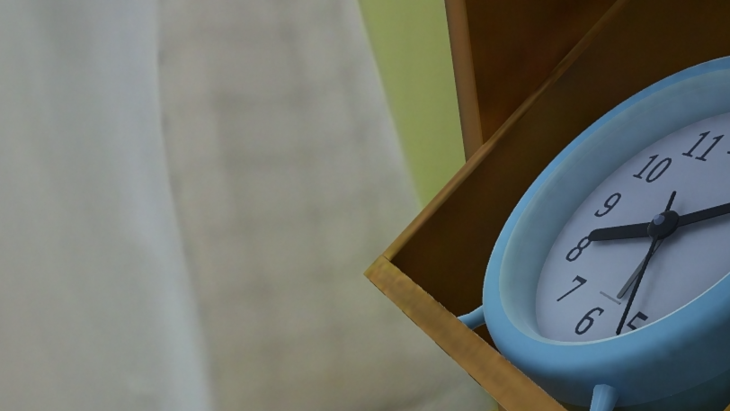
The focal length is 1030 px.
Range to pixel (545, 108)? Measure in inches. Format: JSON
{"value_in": 10.6}
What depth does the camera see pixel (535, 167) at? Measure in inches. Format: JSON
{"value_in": 10.7}
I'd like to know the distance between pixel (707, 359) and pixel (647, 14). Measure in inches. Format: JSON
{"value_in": 4.8}
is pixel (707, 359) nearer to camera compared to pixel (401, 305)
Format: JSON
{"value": true}
